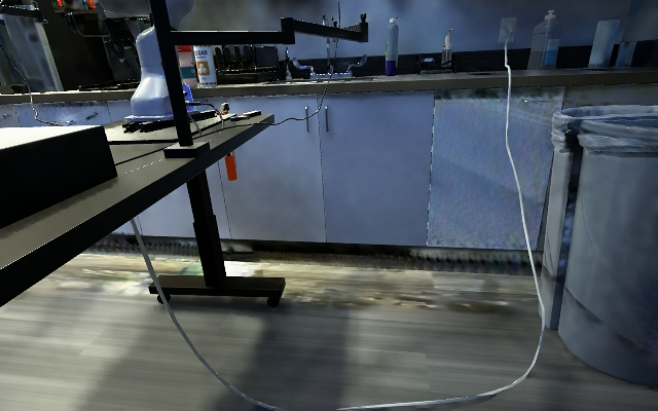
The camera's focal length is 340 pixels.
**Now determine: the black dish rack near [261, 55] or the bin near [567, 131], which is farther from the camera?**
the black dish rack

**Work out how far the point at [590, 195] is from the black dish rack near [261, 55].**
about 1.45 m

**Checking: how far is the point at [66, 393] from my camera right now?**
about 1.09 m

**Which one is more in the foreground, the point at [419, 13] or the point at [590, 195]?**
the point at [590, 195]

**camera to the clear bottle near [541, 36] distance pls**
about 1.63 m

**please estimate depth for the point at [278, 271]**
about 1.69 m

